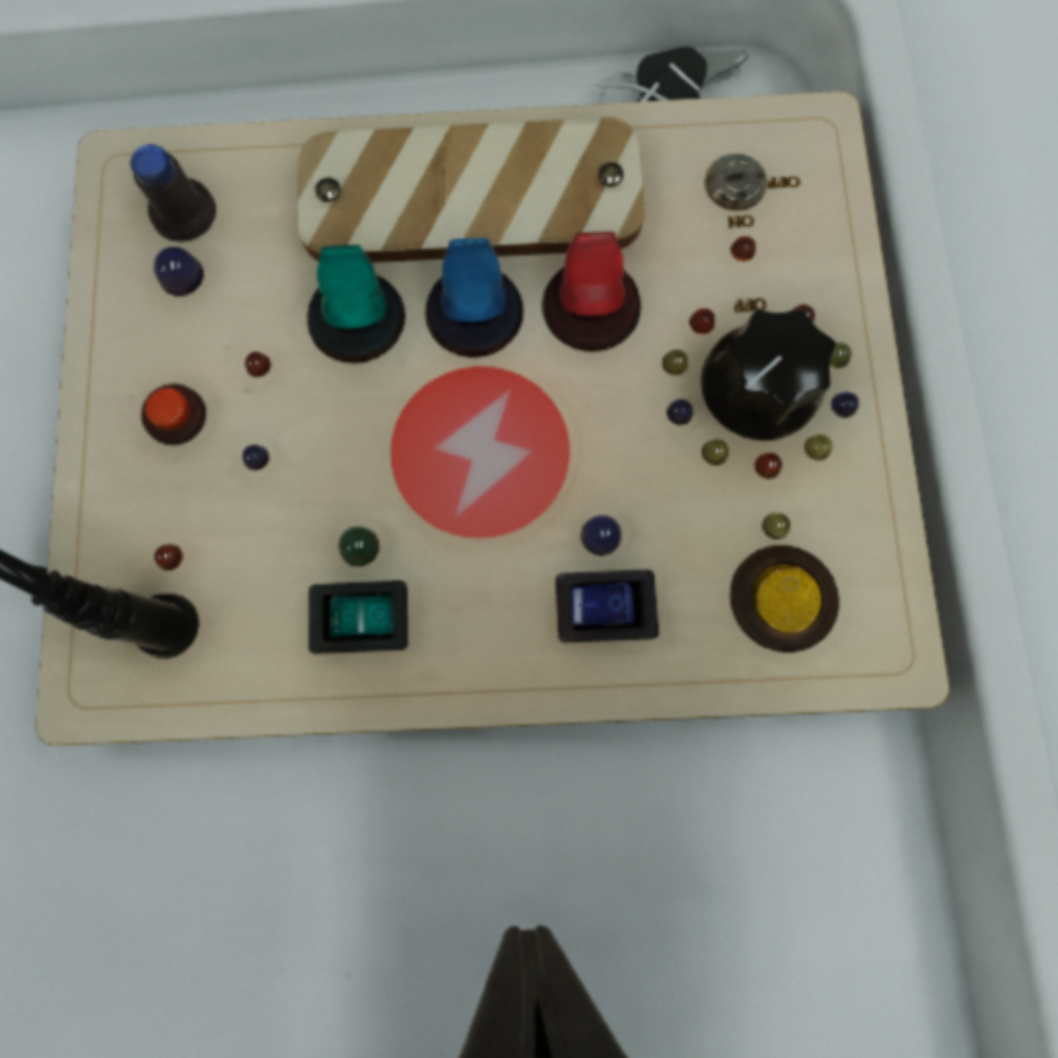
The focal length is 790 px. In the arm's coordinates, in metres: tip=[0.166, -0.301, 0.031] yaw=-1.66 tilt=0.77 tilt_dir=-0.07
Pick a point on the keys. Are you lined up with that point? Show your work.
Keys: at (667, 73)
Going straight down, the gripper lands at: (520, 839)
Gap right in the image ≈ 0.042 m
Gap up in the image ≈ 0.205 m
Image right, in the arm's axes = (cos(yaw), sin(yaw)) = (cos(-1.66), sin(-1.66)) = (-0.089, -0.996)
Image up, in the arm's axes = (-sin(yaw), cos(yaw)) = (0.996, -0.089)
Move = gap right · image right + gap up · image up = 0.042 · (-0.089, -0.996) + 0.205 · (0.996, -0.089) = (0.200, -0.060) m
New position = tip + move = (0.166, -0.301) + (0.200, -0.060) = (0.366, -0.361) m
Distance to move = √(0.200² + (-0.060)²) = 0.209 m
Lined up (within 0.02 m)? 0.209 ≥ 0.02, so no
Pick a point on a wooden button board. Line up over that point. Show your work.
Wooden button board: at (416, 346)
Going straight down, the gripper lands at: (520, 839)
Gap right in the image ≈ -0.024 m
Gap up in the image ≈ 0.113 m
Image right, in the arm's axes = (cos(yaw), sin(yaw)) = (cos(-1.66), sin(-1.66)) = (-0.089, -0.996)
Image up, in the arm's axes = (-sin(yaw), cos(yaw)) = (0.996, -0.089)
Move = gap right · image right + gap up · image up = -0.024 · (-0.089, -0.996) + 0.113 · (0.996, -0.089) = (0.115, 0.014) m
New position = tip + move = (0.166, -0.301) + (0.115, 0.014) = (0.281, -0.287) m
Distance to move = √(0.115² + 0.014²) = 0.116 m
Already lined up (within 0.02 m)? 0.116 ≥ 0.02, so no
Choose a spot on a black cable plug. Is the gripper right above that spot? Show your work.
Black cable plug: at (167, 620)
Going straight down, the gripper lands at: (520, 839)
Gap right in the image ≈ -0.073 m
Gap up in the image ≈ 0.050 m
Image right, in the arm's axes = (cos(yaw), sin(yaw)) = (cos(-1.66), sin(-1.66)) = (-0.089, -0.996)
Image up, in the arm's axes = (-sin(yaw), cos(yaw)) = (0.996, -0.089)
Move = gap right · image right + gap up · image up = -0.073 · (-0.089, -0.996) + 0.050 · (0.996, -0.089) = (0.056, 0.068) m
New position = tip + move = (0.166, -0.301) + (0.056, 0.068) = (0.222, -0.233) m
Distance to move = √(0.056² + 0.068²) = 0.088 m
Lined up (within 0.02 m)? 0.088 ≥ 0.02, so no
